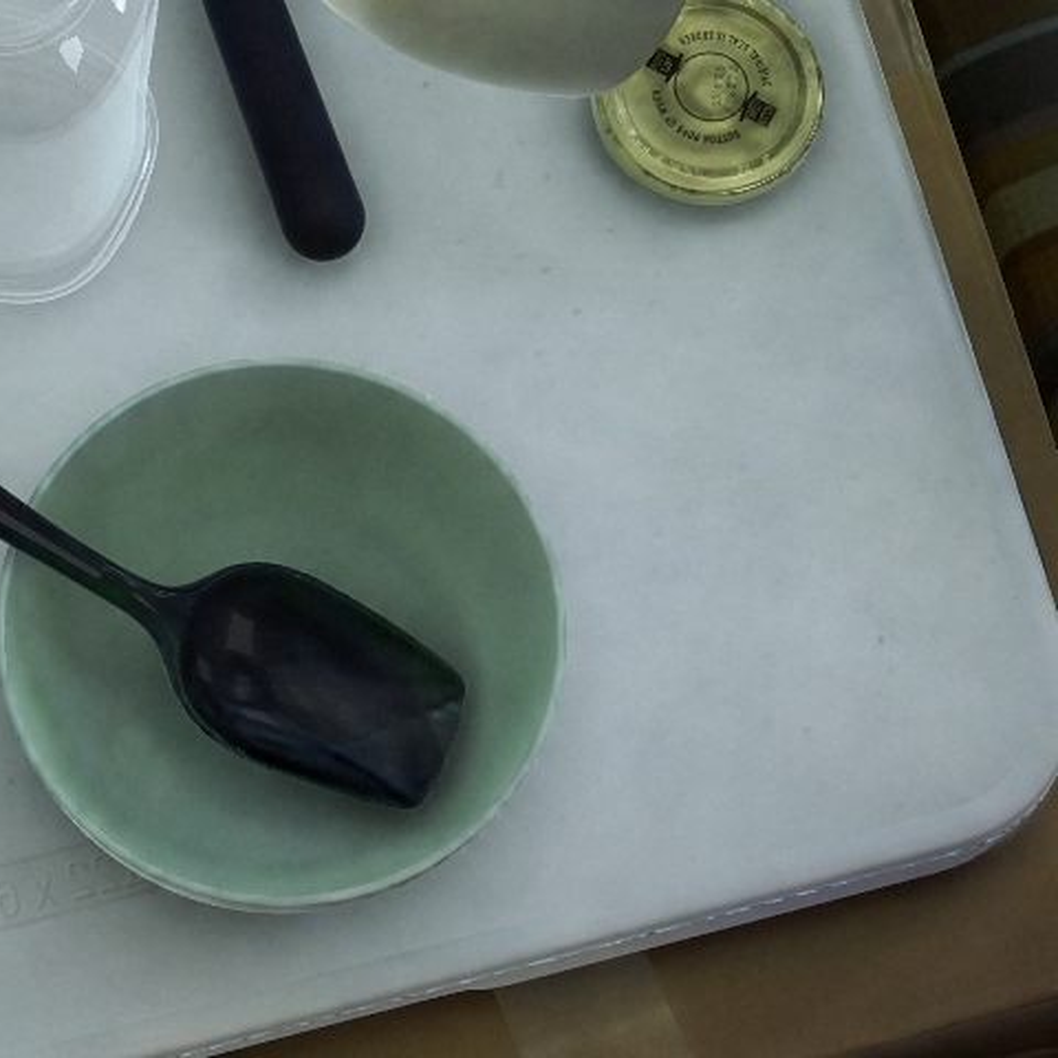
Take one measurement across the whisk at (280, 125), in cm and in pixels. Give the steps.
Actual size ~ 2.3 cm
Edges: (249, 137), (326, 109)
Size in pixels = sqrt((326 - 249)**2 + (137 - 109)**2) = 82 px
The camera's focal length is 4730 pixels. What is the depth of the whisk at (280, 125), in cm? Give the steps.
Distance from the camera = focal length * actual size / size in pixels = 4730 * 2.3 / 82 = 132.7 cm
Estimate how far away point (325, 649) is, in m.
1.28
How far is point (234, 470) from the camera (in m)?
1.29
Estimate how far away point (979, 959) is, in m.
1.33
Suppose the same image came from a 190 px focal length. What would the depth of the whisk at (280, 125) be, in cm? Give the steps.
Distance from the camera = focal length * actual size / size in pixels = 190 * 2.3 / 82 = 5.3 cm
